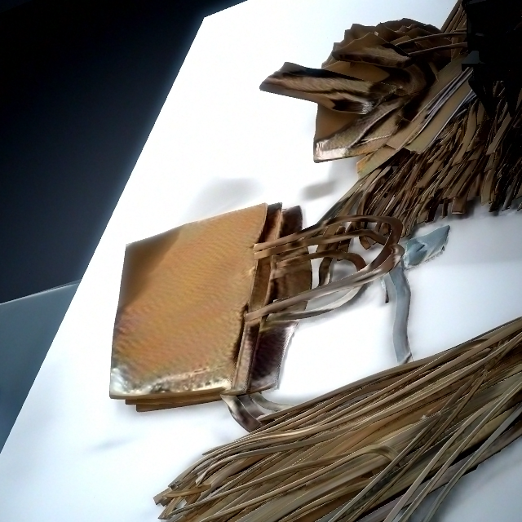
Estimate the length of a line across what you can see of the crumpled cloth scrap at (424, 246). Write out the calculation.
Physical span ~ 8.4 cm
Edges: (403, 257), (447, 235)
Span in pixels = sqrt((447 - 403)**2 + (257 - 235)**2) = 49 px
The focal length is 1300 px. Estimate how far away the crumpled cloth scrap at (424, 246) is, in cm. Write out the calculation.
Depth = focal length * physical span / span in pixels = 1300 * 8.4 / 49 = 222.9 cm
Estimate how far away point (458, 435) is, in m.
1.77
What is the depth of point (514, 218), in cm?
219.1
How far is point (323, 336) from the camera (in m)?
2.17
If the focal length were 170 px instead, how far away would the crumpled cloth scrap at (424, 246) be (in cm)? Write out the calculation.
Depth = focal length * physical span / span in pixels = 170 * 8.4 / 49 = 29.1 cm
